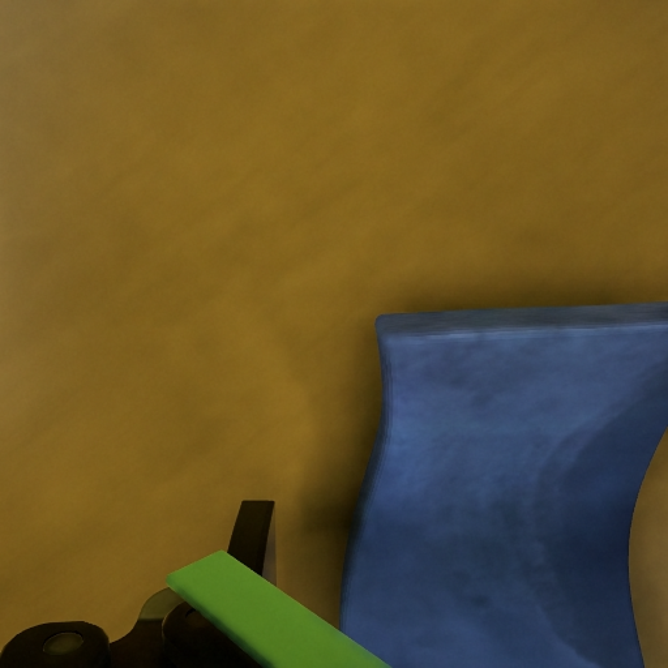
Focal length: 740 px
Query: Please state the horizontal and vertical adjustment that aligns the gripper's axis with point column 1, row 568.
Result: Left 4.3 inches, down 0.6 inches
Query: Give the fingertip-relative position of point column 664, row 93, gripper frame.
Result: Right 1.5 inches, up 3.6 inches, forward 0.2 inches
Query: To point directly at point column 372, row 322, which way does the arm need to shift in the wrist camera view, upward or downward?
Result: Up
Query: Which side would I find point column 372, row 322 on relative to my fingers, left or right?
Result: Left
